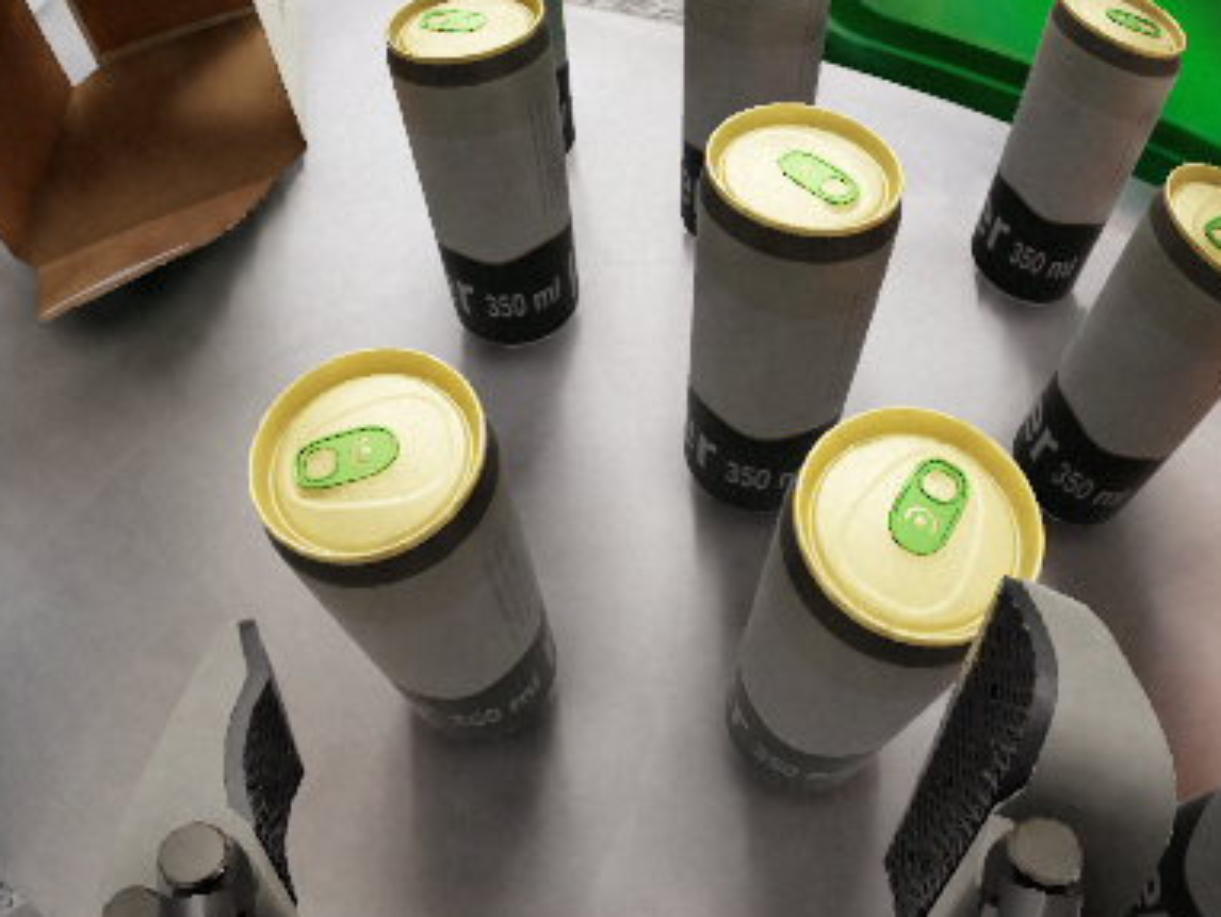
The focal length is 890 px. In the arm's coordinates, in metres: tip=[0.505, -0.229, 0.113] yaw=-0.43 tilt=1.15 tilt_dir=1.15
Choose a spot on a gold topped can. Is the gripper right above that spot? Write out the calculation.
Gold topped can: at (388, 557)
Where the gripper would land: (631, 805)
Error right in the picture ≈ -0.048 m
Error up in the picture ≈ 0.025 m
Picture right, in the arm's axes = (cos(yaw), sin(yaw)) = (cos(-0.43), sin(-0.43)) = (0.909, -0.417)
Picture up, in the arm's axes = (-sin(yaw), cos(yaw)) = (0.417, 0.909)
Move = error right × picture right + error up × picture up = -0.048 × (0.909, -0.417) + 0.025 × (0.417, 0.909) = (-0.033, 0.043) m
New position = tip + move = (0.505, -0.229) + (-0.033, 0.043) = (0.472, -0.186) m
Distance to move = √((-0.033)² + 0.043²) = 0.054 m
Lined up (within 0.02 m)? 0.054 ≥ 0.02, so no
